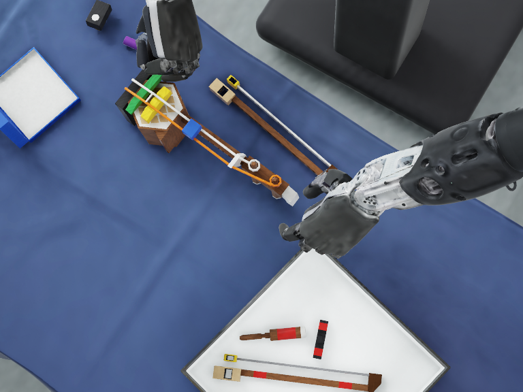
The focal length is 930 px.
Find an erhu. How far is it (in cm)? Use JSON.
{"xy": [166, 132], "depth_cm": 131.1}
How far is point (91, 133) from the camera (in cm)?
140.6
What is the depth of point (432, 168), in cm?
104.6
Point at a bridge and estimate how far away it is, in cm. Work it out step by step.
Location: (321, 341)
Opposite edges: (316, 358), (324, 320)
Apparent size = √((324 − 316)² + (358 − 320)²) = 39 px
Actual size ≈ 5.4 cm
Distance from the camera = focal length × actual size / apparent size = 930 × 5.4 / 39 = 128.8 cm
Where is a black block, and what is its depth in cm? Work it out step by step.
Location: (100, 18)
Opposite edges: (92, 27), (105, 2)
Apparent size = √((105 − 92)² + (27 − 2)²) = 28 px
Actual size ≈ 4.3 cm
Distance from the camera = focal length × actual size / apparent size = 930 × 4.3 / 28 = 142.8 cm
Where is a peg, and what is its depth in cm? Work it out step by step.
Location: (281, 333)
Opposite edges: (239, 338), (305, 332)
Apparent size = √((305 − 239)² + (338 − 332)²) = 66 px
Actual size ≈ 9.4 cm
Distance from the camera = focal length × actual size / apparent size = 930 × 9.4 / 66 = 132.5 cm
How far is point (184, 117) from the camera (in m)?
1.293
